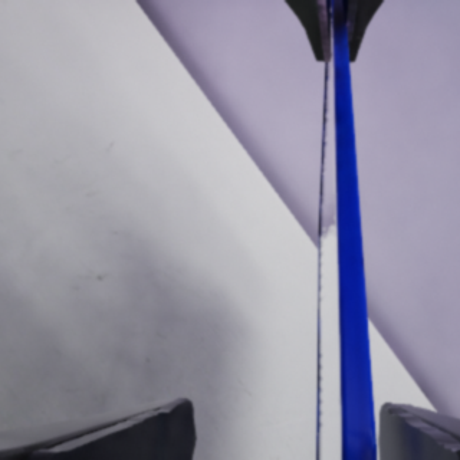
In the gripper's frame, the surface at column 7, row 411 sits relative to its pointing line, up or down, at 144 mm down.
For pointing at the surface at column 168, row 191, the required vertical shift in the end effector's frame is down.
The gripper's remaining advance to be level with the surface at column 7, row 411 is 129 mm.
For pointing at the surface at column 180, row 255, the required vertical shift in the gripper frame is down.
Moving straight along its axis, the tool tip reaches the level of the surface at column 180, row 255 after 312 mm.
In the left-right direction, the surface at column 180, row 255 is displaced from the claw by 106 mm to the left.
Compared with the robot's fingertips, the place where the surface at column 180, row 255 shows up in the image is higher.
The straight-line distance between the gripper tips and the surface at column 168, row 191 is 408 mm.
